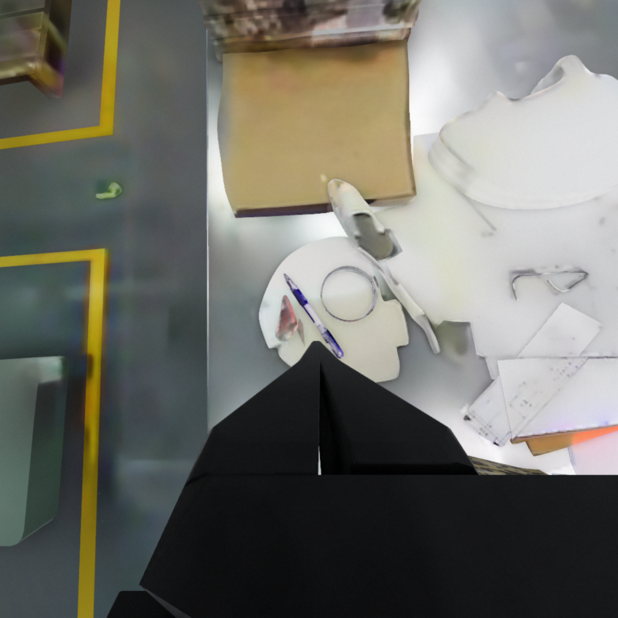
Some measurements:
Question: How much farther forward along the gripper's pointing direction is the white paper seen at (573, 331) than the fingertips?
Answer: About 15.8 centimeters along the axis.

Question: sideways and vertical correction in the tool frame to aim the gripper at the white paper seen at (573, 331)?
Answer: Aligning the claw with the white paper seen at (573, 331) in the end effector's frame takes 36.5 centimeters right and 8.2 centimeters down.

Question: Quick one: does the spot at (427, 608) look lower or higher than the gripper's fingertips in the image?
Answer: In the image, the spot at (427, 608) appears lower than the gripper's fingertips.

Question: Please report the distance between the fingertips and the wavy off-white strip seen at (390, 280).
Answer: Around 24.0 centimeters, I'd say.

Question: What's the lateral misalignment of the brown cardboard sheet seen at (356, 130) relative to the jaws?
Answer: Should be 7.4 centimeters right.

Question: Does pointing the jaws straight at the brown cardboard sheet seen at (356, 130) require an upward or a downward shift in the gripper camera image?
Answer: Move up in the image.

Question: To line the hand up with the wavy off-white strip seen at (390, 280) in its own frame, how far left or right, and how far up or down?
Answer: The gripper should go 11.8 centimeters right and 2.4 centimeters down.

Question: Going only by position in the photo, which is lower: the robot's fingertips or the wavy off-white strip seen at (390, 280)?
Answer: The robot's fingertips are lower in the photo.

